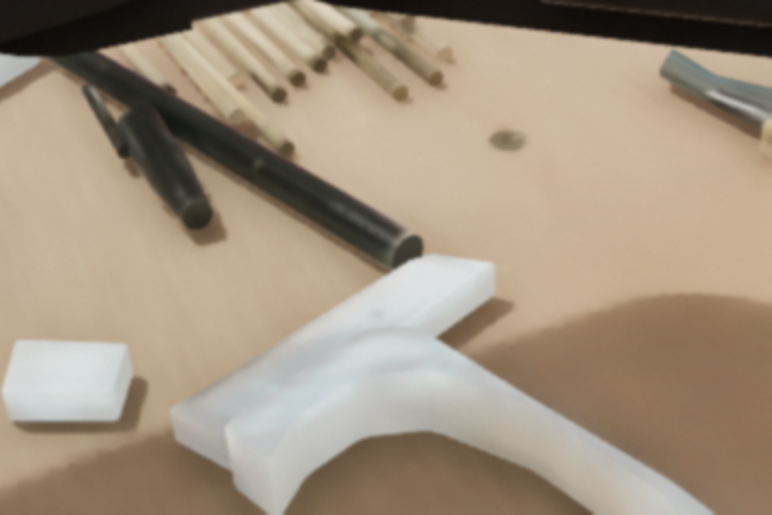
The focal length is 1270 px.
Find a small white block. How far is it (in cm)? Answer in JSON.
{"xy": [35, 385], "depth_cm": 23.4}
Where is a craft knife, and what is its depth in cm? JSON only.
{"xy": [676, 71], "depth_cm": 30.6}
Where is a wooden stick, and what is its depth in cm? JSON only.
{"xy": [264, 13], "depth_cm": 36.2}
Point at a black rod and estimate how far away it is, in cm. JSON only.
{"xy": [384, 232], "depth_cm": 25.9}
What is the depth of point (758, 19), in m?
0.157
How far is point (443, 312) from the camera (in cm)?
24.1
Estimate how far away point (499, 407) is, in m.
0.208
